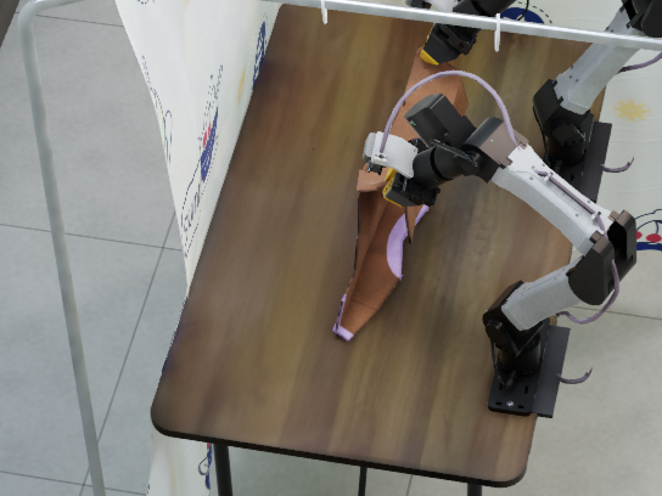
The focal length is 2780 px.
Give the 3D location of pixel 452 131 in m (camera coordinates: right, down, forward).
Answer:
(0.179, -0.171, 4.098)

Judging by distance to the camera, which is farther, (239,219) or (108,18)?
(108,18)

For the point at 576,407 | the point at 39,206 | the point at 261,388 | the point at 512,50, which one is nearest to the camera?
the point at 261,388

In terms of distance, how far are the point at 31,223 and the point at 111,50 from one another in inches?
20.11

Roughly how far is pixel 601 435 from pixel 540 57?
2.617 feet

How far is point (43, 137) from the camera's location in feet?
12.29

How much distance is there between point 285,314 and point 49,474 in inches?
35.88

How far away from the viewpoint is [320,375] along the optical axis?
14.485 feet

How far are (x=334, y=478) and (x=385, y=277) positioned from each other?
2.537 feet

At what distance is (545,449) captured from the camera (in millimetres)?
5225

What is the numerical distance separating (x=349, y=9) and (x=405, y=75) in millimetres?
1298

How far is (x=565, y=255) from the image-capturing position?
14.971 ft

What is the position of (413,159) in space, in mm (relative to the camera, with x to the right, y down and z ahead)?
(124, -133, 4196)

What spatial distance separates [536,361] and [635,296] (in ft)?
3.69

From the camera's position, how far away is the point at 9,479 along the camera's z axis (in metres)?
5.22

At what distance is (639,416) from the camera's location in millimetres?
5269

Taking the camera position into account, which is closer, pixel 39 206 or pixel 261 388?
pixel 261 388

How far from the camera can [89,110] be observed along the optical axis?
5.84 meters

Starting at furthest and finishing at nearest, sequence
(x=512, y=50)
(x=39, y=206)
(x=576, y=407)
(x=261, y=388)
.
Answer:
(x=39, y=206) > (x=576, y=407) > (x=512, y=50) > (x=261, y=388)

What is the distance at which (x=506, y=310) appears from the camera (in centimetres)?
428.0

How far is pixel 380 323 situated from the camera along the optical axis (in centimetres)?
448.0

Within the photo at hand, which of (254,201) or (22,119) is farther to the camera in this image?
(22,119)

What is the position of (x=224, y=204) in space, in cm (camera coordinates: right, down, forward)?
(-17.9, -7.3, 466.0)
